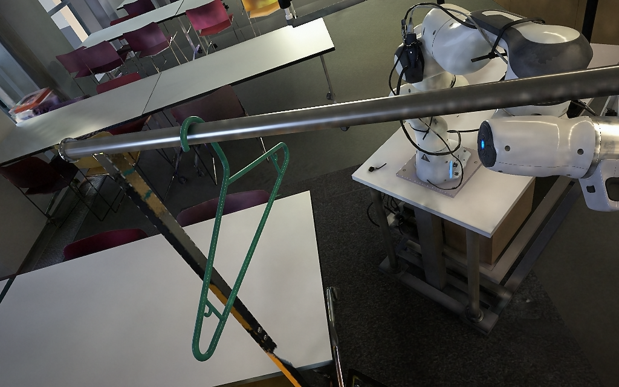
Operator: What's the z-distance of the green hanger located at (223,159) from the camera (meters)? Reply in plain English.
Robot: 0.54 m.
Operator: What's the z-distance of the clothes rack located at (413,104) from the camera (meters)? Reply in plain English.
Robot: 0.38 m.
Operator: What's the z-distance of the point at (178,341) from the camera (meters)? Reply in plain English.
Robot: 1.31 m.
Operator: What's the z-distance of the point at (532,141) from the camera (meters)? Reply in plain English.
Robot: 0.52 m.
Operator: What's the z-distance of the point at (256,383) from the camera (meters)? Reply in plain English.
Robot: 1.45 m.
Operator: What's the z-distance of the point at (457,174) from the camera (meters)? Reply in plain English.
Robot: 1.41 m.
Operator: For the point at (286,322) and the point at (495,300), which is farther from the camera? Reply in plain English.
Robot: Farther: the point at (495,300)
